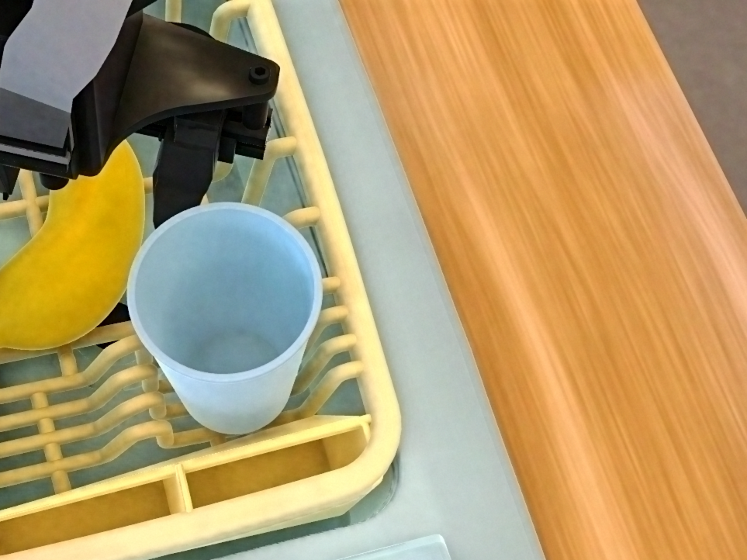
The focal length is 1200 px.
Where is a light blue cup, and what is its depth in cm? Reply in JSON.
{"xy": [218, 307], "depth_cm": 34.3}
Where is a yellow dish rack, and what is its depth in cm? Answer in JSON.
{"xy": [32, 543], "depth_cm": 33.8}
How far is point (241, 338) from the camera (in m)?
0.358
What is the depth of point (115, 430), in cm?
37.5
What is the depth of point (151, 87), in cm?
28.7
